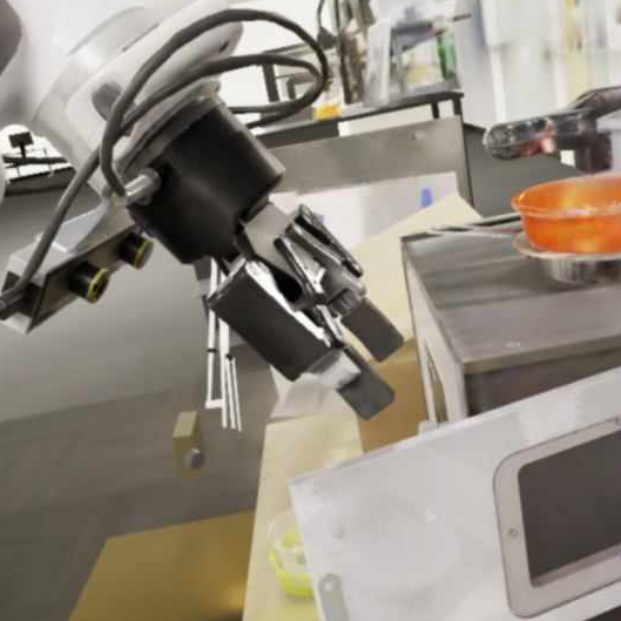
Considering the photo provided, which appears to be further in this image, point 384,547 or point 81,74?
point 384,547

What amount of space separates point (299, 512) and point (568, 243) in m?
0.26

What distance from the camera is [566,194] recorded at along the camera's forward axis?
1.846ft

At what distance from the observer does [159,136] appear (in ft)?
1.15

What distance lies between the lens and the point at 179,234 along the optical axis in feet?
1.21

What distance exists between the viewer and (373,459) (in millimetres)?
359

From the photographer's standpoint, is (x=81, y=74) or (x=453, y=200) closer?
(x=81, y=74)

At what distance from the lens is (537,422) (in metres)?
0.38

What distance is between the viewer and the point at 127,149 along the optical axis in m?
0.34

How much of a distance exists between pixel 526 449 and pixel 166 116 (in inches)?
9.75

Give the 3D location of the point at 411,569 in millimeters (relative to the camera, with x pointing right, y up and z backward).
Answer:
(53, -136, -381)

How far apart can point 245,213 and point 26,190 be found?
0.645 ft

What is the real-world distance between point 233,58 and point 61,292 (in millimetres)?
153

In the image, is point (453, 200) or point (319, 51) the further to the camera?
point (453, 200)

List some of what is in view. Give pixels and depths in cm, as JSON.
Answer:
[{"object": "microwave door", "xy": [463, 527], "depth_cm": 38.5}]

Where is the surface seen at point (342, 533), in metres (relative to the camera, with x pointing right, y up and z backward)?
(0.016, -0.111, -0.362)

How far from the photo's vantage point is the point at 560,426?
388 mm

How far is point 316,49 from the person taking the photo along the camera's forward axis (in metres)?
0.36
